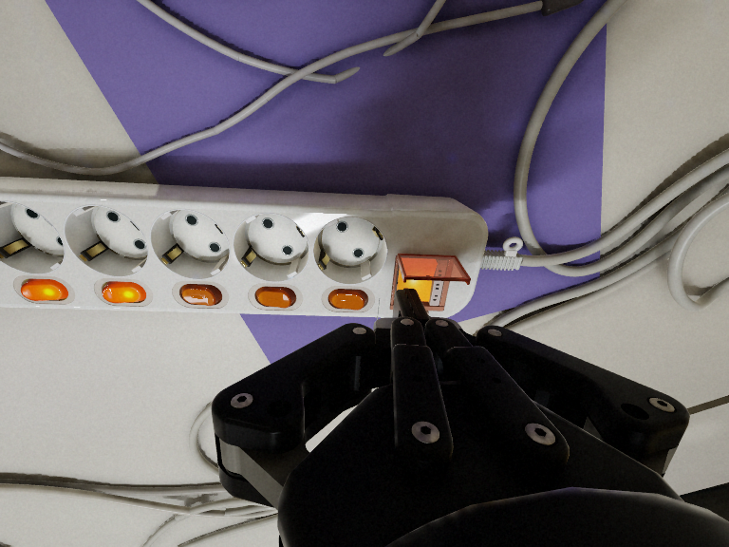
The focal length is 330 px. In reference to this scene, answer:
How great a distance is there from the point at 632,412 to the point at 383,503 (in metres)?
0.073

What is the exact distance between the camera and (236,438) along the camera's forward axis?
79 millimetres

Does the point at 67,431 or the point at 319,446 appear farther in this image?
the point at 67,431

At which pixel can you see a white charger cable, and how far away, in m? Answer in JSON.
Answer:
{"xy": [306, 72], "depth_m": 0.165}

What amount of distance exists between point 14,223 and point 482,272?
282 millimetres

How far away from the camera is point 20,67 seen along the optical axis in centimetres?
16.8

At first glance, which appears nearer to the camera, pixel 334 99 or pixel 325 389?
pixel 325 389

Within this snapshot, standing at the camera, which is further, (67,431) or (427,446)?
(67,431)

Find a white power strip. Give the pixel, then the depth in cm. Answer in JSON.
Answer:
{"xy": [346, 253], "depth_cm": 19.8}

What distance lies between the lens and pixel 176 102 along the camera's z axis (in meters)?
0.176

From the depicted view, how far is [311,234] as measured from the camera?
173 mm

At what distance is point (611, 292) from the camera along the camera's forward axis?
248 mm

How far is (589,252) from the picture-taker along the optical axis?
0.221 meters

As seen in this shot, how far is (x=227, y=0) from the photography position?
0.516ft

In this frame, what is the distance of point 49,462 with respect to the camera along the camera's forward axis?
317 millimetres

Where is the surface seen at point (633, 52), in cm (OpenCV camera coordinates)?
(14.2, -11.7, 17.5)

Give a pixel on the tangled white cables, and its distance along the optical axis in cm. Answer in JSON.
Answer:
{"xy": [551, 261], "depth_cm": 21.5}

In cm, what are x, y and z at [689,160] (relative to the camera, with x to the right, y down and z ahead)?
(20.0, -6.9, 20.4)

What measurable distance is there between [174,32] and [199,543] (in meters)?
0.495

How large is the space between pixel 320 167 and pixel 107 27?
0.389 ft
